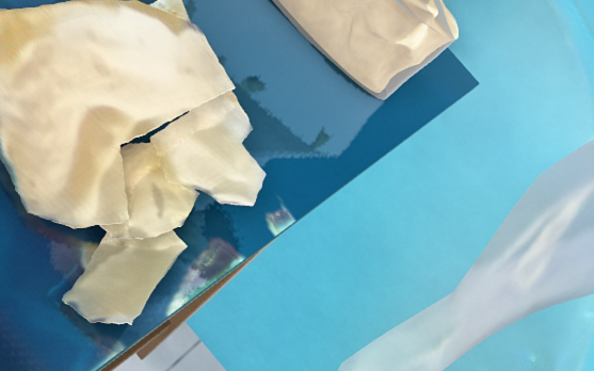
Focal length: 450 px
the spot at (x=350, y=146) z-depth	20.4 centimeters.
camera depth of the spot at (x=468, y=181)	41.8 centimeters.
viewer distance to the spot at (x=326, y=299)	60.8 centimeters.
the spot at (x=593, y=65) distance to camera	32.7 centimeters.
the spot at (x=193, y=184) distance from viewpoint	12.9 centimeters.
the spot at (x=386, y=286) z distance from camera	53.4 centimeters.
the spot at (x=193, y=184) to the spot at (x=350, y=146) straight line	9.3 centimeters.
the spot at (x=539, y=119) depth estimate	36.2 centimeters.
